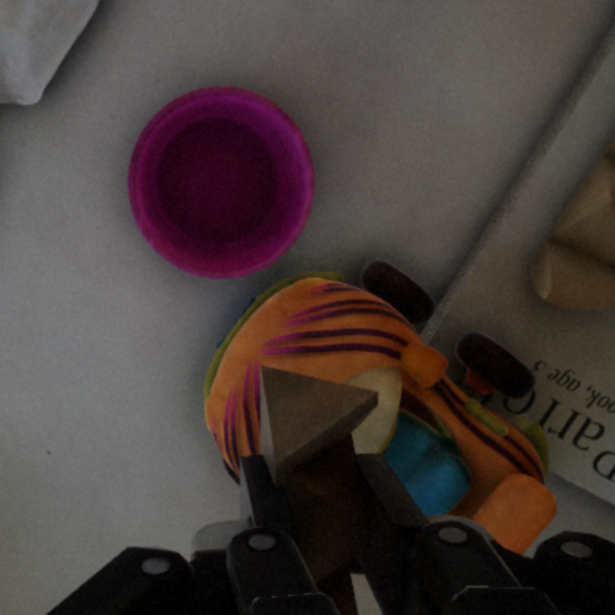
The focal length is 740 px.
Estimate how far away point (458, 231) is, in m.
0.279
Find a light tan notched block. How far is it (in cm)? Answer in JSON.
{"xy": [601, 223], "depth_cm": 24.8}
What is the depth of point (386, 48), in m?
0.261
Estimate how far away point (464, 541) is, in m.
0.123
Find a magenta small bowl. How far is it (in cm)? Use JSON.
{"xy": [188, 194], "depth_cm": 26.9}
